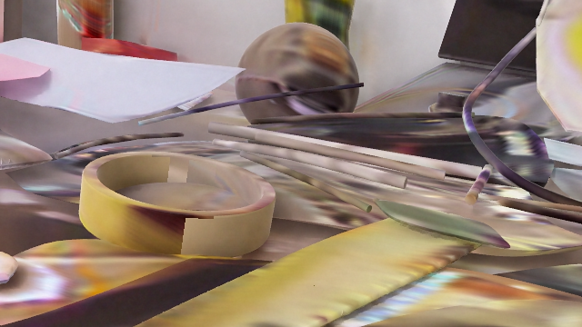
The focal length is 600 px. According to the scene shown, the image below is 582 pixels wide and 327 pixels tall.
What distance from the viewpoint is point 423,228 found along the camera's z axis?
26.8 cm

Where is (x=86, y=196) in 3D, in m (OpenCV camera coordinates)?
(-0.087, 0.014, 0.257)

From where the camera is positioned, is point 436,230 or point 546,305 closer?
point 546,305

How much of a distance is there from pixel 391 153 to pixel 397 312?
17.2cm

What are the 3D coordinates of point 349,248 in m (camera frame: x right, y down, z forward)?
(0.023, 0.034, 0.242)

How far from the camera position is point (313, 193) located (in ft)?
1.057

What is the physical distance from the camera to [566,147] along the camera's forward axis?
40.9 cm

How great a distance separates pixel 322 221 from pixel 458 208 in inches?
3.24

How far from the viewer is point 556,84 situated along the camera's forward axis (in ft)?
1.470

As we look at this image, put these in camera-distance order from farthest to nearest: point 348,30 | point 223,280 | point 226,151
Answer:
point 348,30
point 226,151
point 223,280

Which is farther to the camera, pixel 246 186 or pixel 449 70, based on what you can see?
pixel 449 70

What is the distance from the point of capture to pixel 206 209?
29.5 cm

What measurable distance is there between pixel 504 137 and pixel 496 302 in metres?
0.213

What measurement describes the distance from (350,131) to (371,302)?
0.214m

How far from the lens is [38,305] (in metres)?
0.200

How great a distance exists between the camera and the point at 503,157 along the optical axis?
397 millimetres

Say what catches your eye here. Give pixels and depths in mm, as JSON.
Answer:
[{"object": "white paper sheet", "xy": [132, 78], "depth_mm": 428}, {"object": "thin beige stick", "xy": [326, 164], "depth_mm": 353}, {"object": "pink paper sheet", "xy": [7, 66], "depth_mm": 422}]

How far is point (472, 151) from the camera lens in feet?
1.325
